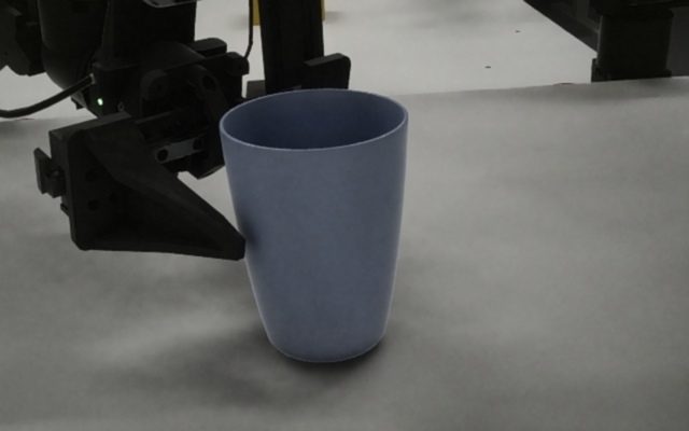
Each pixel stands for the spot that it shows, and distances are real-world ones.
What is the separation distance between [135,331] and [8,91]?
1.946ft

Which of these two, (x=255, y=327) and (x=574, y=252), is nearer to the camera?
(x=255, y=327)

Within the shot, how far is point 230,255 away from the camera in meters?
0.335

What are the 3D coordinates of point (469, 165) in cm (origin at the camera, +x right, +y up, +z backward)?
(8.5, 3.4, -56.2)

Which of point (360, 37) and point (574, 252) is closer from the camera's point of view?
point (574, 252)

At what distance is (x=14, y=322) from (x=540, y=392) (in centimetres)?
25.2

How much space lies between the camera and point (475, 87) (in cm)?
83.1

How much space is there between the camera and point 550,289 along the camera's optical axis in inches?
16.25

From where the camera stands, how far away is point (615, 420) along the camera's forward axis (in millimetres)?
323

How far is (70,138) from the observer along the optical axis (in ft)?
1.107

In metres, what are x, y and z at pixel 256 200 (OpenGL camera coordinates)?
(-0.034, 0.006, -0.324)

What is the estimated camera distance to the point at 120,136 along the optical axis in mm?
347

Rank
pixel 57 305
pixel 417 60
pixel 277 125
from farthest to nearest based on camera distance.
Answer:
pixel 417 60 → pixel 57 305 → pixel 277 125

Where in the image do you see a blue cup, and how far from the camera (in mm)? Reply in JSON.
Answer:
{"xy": [345, 177], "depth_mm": 313}

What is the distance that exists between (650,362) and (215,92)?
0.758 feet

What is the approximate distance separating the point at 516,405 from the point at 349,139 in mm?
138

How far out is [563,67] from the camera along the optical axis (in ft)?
2.898

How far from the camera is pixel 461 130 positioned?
624 mm
